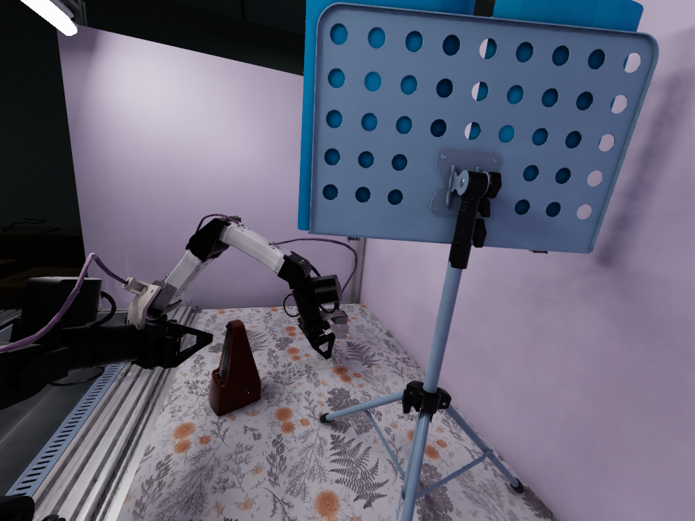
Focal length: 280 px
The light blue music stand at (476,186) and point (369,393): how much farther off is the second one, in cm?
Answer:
Around 41.7 centimeters, I think.
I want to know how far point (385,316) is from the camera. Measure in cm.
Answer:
Estimated at 110.3 centimeters.
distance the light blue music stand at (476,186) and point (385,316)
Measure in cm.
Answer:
I get 84.4 centimeters.
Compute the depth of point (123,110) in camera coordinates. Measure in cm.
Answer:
Its depth is about 90.6 centimeters.
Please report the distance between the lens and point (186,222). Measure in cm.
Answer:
Maybe 104.1 centimeters.
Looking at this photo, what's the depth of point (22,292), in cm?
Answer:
143.8 centimeters from the camera.
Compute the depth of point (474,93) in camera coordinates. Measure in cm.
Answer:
Looks like 67.4 centimeters.
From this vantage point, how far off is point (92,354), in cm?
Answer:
It's 37.3 centimeters away.
